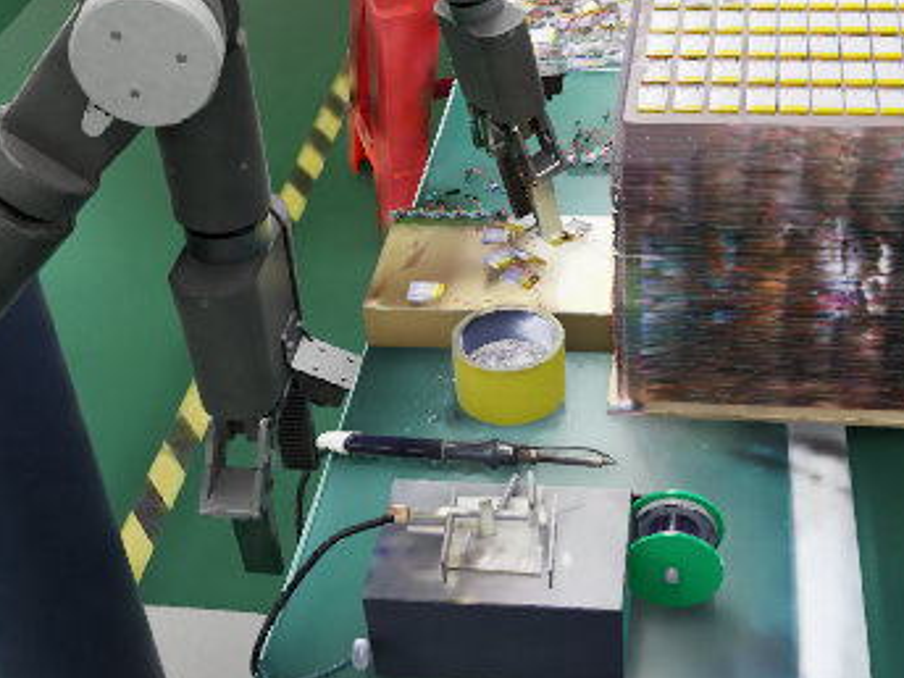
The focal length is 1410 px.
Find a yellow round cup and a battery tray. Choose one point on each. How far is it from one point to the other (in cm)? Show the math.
Yellow round cup: pixel (521, 403), depth: about 108.5 cm
Battery tray: pixel (634, 122), depth: about 94.9 cm
Gap in the image plane: about 20.7 cm
Depth gap = 108.5 - 94.9 = 13.6 cm
Total distance = sqrt(gap in the image plane^2 + depth gap^2) = sqrt(20.7^2 + 13.6^2) = 24.8 cm
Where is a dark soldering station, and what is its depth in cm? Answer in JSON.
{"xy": [445, 582], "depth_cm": 86.5}
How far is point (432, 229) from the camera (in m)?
1.25
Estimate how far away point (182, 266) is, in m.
0.68
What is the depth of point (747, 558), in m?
0.98
